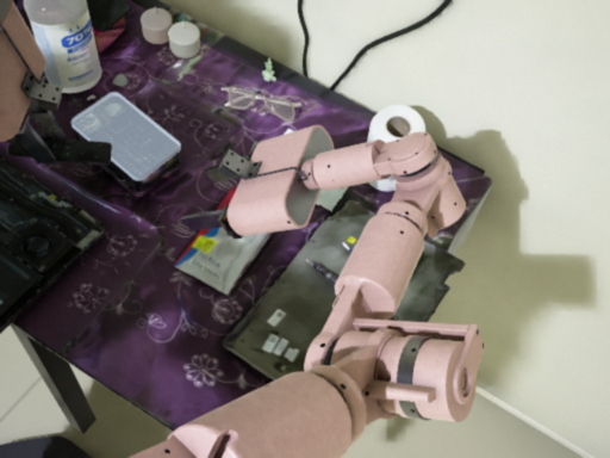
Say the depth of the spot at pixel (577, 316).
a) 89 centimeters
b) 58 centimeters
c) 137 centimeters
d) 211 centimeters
c

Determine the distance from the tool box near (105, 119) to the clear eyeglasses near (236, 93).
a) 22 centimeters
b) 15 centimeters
a

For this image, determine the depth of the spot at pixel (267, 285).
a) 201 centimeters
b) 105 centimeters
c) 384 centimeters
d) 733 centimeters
b

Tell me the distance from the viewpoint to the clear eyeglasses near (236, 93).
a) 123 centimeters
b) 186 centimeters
a

